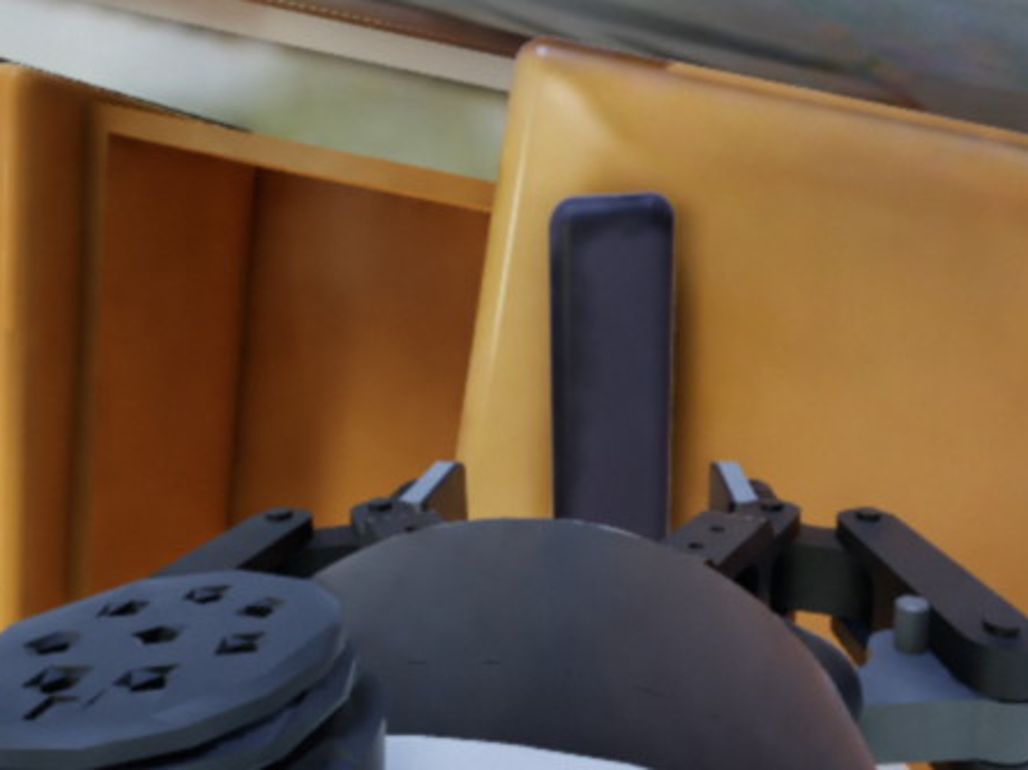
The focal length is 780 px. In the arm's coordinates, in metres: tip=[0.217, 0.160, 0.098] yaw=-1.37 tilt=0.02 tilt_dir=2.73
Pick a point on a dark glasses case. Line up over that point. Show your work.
Dark glasses case: at (618, 342)
Going straight down, the gripper lands at: (595, 458)
Gap right in the image ~ 0.007 m
Gap up in the image ~ 0.036 m
Image right, in the arm's axes = (cos(yaw), sin(yaw)) = (cos(-1.37), sin(-1.37)) = (0.199, -0.980)
Image up, in the arm's axes = (-sin(yaw), cos(yaw)) = (0.980, 0.199)
Move = gap right * image right + gap up * image up = 0.007 * (0.199, -0.980) + 0.036 * (0.980, 0.199) = (0.037, 0.000) m
Goal = tip + move = (0.217, 0.160) + (0.037, 0.000) = (0.254, 0.160) m
Distance to move = sqrt(0.037**2 + 0.000**2) = 0.037 m
Lined up to begin with (within 0.02 m)? 0.037 >= 0.02, so no
